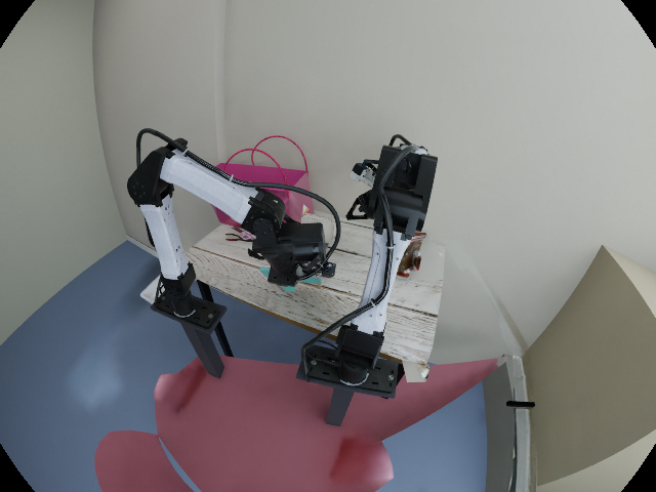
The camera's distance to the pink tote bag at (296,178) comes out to 1079 mm.
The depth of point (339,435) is 724 mm.
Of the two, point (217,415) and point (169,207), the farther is point (217,415).
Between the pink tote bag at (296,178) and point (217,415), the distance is 975 mm.
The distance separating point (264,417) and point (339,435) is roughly 262 mm.
